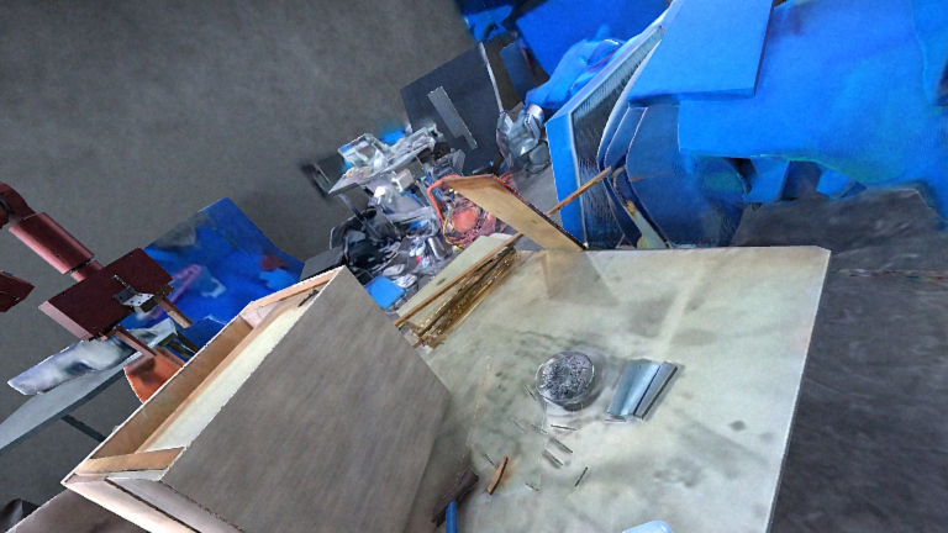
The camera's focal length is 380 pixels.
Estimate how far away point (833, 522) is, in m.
0.79
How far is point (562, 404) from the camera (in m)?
0.71
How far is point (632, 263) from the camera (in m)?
0.95
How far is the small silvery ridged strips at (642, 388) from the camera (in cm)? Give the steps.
Real size ≈ 7.2 cm
Edge pixels: (619, 380), (658, 395)
Size in pixels = √((658 − 619)² + (395 − 380)²) = 42 px
Depth = focal length × real size / size in pixels = 380 × 7.2 / 42 = 65.1 cm
